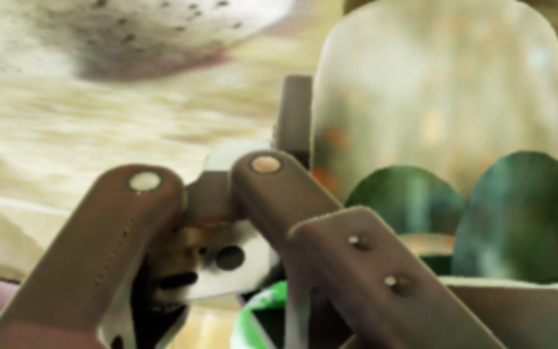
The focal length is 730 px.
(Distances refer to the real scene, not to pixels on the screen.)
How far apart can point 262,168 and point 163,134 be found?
0.665 ft

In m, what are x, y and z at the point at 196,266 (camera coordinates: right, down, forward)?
(-0.013, 0.015, 0.119)

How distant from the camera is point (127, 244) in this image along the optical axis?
0.10m

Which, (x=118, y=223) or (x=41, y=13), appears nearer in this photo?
(x=118, y=223)

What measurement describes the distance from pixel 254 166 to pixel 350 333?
31mm

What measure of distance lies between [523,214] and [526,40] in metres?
0.05

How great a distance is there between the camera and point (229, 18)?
0.705 feet

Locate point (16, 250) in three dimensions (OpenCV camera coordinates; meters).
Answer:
(-0.146, 0.042, 0.427)

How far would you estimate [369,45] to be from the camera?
0.541 ft

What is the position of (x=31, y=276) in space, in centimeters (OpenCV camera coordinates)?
(-3.1, 1.3, 9.6)

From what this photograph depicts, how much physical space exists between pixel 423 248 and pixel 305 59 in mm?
116

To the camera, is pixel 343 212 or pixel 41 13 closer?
pixel 343 212

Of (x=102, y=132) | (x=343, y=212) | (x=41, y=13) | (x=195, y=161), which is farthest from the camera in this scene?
(x=195, y=161)

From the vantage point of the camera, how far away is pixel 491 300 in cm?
9.5

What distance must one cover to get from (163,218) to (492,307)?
4.9 cm

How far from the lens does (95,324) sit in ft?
0.29

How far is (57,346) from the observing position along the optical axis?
3.38 inches

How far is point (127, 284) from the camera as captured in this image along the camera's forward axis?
0.330 feet

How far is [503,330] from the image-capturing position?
90mm

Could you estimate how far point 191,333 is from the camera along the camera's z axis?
1.652ft

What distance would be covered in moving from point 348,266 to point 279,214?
0.064ft

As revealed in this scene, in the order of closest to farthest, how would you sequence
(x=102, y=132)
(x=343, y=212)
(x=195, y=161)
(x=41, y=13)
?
(x=343, y=212) → (x=41, y=13) → (x=102, y=132) → (x=195, y=161)
